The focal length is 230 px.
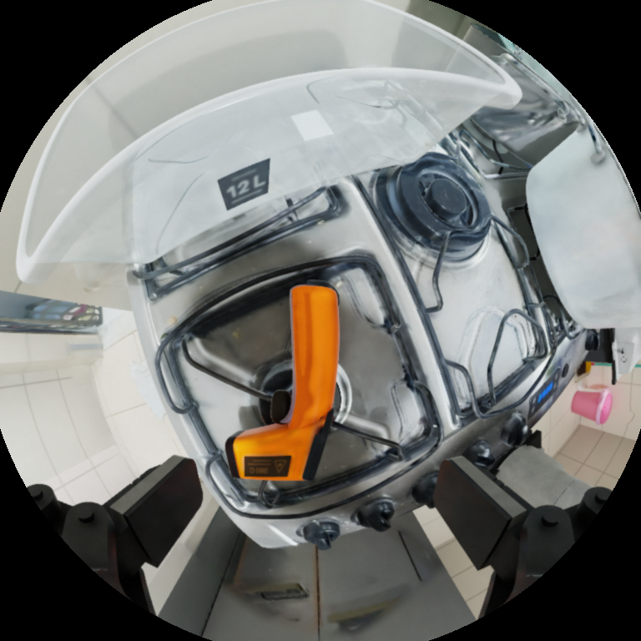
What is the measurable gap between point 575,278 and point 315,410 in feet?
1.002

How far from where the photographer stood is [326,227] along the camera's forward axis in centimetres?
22.3

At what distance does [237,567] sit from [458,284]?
135.0 centimetres

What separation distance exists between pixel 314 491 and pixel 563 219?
1.333ft

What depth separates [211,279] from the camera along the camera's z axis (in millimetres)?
217

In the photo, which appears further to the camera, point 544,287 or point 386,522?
point 544,287

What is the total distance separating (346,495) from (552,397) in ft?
1.216

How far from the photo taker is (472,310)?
0.230 meters

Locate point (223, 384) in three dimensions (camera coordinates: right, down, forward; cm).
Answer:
(-9.9, 6.5, 21.8)

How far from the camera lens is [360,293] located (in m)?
0.227

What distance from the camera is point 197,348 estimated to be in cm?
22.0

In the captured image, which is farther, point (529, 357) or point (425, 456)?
point (529, 357)

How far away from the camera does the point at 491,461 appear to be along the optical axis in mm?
191

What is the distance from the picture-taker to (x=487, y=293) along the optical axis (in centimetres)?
23.2

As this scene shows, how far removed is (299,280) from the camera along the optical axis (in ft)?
0.743

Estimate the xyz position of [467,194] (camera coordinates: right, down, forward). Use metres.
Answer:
(0.184, -0.157, 0.221)

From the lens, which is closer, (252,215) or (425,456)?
(425,456)
